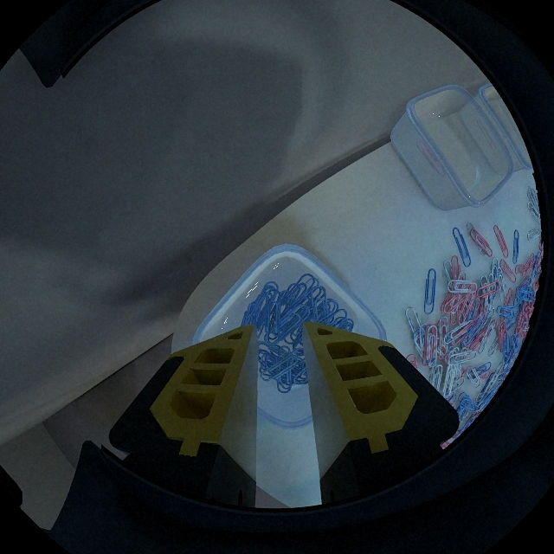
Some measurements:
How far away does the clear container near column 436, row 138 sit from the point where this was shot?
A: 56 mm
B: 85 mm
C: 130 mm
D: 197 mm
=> C
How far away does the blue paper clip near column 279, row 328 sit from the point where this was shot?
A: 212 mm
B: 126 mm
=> B
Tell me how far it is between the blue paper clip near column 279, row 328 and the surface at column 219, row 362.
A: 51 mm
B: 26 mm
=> A
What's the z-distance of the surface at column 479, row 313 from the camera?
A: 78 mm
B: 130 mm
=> B
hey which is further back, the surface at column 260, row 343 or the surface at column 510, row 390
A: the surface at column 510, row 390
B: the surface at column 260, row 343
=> B
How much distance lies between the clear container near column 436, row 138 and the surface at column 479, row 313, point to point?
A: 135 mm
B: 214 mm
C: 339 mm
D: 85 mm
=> A
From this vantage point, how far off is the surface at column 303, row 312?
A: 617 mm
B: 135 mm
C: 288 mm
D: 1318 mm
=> B
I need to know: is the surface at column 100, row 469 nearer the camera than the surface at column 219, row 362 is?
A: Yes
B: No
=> A
